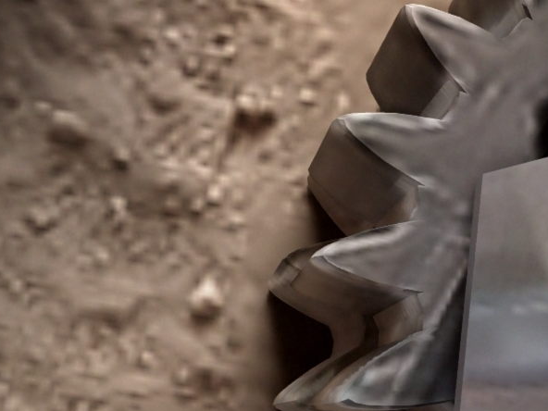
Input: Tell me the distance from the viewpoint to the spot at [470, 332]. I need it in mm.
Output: Roughly 223 millimetres from the viewpoint.
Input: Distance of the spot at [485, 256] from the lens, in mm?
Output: 226 millimetres.
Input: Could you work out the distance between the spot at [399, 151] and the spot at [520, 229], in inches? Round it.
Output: That's roughly 1 inch.
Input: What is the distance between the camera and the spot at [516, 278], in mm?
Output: Close to 226 millimetres.
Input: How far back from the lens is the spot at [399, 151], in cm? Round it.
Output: That's 23 centimetres.
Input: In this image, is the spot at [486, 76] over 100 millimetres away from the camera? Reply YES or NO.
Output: YES.
